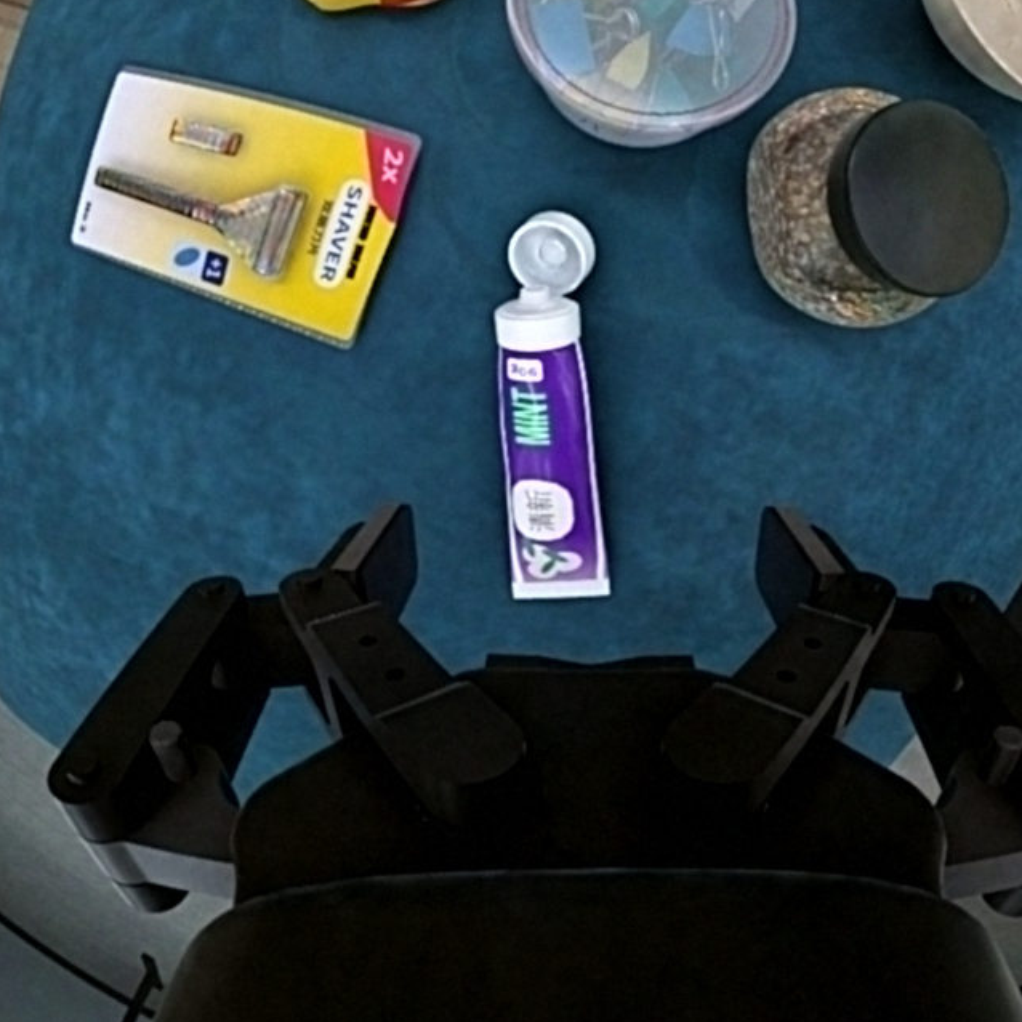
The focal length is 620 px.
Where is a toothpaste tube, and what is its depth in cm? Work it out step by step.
Location: (561, 418)
Edges: (501, 406), (589, 403)
Size in pixels = √((589 − 501)² + (406 − 403)²) = 88 px
True size ≈ 3.5 cm
Depth = focal length × true size ÷ size in pixels = 620 × 3.5 ÷ 88 = 24.7 cm
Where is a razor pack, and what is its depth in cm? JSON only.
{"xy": [204, 170], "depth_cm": 23.9}
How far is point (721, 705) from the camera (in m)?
0.06
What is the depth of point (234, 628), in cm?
9.3
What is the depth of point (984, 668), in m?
0.07
